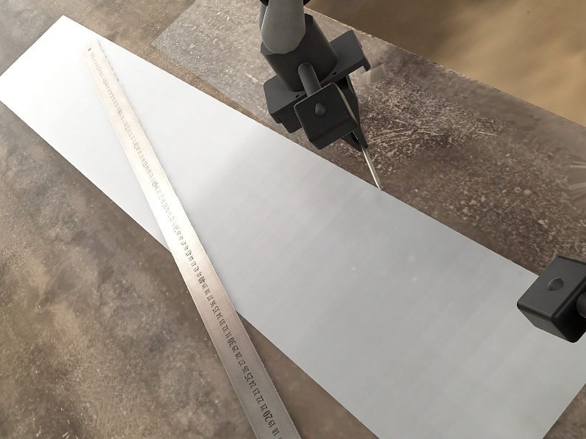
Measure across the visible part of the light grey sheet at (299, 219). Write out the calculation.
Real size ~ 19.4 cm
Edges: (245, 319), (331, 162)
Size in pixels = sqrt((331 - 245)**2 + (319 - 162)**2) = 179 px
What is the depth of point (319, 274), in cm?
82.7
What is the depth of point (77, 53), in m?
1.39
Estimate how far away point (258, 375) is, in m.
0.79
